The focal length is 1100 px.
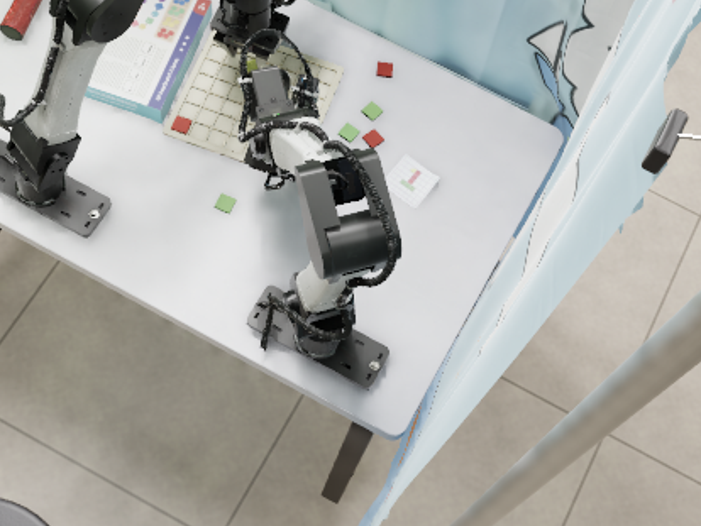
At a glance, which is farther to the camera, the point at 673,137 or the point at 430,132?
the point at 430,132

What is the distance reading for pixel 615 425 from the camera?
551 millimetres

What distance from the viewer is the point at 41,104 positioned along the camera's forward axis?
1417 mm

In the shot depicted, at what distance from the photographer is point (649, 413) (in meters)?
2.38

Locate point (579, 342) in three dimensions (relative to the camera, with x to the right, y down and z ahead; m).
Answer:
(0.505, 0.176, 2.427)

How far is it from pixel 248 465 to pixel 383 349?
30.79 inches

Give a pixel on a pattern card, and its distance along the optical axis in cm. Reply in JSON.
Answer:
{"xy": [408, 188], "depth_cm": 167.8}

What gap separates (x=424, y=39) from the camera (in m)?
1.75

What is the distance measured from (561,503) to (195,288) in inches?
41.94

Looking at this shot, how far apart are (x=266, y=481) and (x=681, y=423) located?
35.55 inches

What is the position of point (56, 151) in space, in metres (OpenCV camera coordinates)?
(-0.395, -0.150, 1.481)

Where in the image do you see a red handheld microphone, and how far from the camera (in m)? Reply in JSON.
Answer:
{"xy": [16, 17], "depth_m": 1.679}

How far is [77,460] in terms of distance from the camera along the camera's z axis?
2.20 m

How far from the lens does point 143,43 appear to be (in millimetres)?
1694

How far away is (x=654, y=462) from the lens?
2334 millimetres

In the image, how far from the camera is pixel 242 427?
7.424ft

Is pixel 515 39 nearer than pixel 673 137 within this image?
No

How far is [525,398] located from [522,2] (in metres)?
1.02
